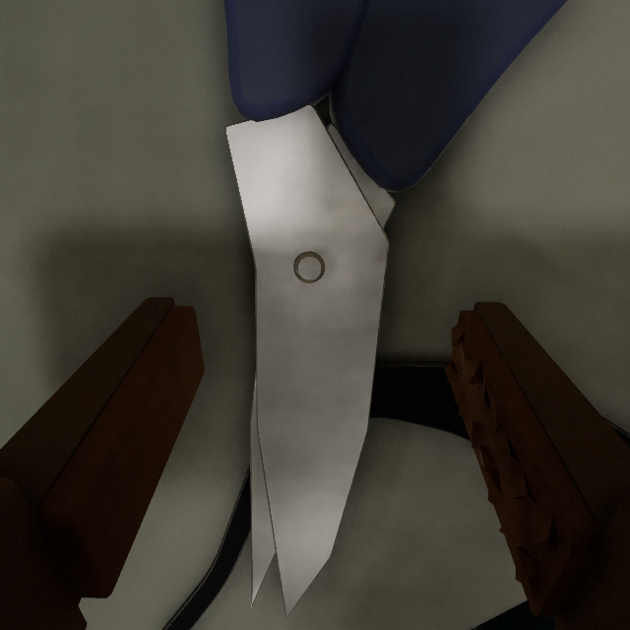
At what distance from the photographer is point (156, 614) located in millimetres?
126

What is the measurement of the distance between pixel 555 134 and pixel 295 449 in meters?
0.082

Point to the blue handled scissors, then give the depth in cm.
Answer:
[427, 65], 7.1 cm

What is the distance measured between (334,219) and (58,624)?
67 mm

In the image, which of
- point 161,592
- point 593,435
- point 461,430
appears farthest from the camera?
point 161,592

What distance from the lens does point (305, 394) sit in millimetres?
94

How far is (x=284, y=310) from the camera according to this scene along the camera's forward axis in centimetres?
8.8

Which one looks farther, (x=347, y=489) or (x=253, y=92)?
(x=347, y=489)

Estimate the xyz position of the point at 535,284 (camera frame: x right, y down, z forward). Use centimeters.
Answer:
(4.6, -0.6, 9.2)

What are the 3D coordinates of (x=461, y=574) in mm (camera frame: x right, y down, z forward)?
(39, 69, 117)

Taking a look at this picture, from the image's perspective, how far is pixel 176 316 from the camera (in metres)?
0.061

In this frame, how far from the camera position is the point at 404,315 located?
0.312 ft

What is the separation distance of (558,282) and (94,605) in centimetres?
14.8

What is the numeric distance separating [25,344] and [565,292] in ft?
0.389

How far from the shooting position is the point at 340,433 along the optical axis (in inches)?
3.79

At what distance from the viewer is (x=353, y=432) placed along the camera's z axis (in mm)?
96

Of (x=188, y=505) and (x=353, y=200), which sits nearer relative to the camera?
(x=353, y=200)

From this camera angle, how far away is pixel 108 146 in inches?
3.40
